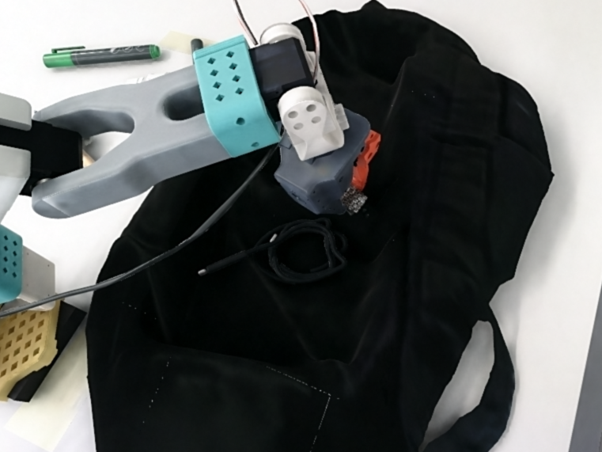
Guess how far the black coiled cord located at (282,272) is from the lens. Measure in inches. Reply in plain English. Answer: 15.4 inches.
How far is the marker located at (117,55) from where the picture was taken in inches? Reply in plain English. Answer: 21.1 inches.
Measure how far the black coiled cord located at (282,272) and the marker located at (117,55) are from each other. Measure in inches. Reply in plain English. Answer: Best guess: 13.0 inches.
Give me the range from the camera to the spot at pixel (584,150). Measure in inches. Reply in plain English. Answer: It's roughly 17.3 inches from the lens.
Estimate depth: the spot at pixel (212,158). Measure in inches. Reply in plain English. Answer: It's roughly 9.9 inches from the lens.
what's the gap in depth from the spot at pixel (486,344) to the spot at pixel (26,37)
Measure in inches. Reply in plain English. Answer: Just about 8.1 inches.
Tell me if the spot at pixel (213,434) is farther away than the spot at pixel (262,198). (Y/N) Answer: N
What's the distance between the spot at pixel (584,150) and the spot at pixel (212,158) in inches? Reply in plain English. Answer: Just about 14.8 inches.
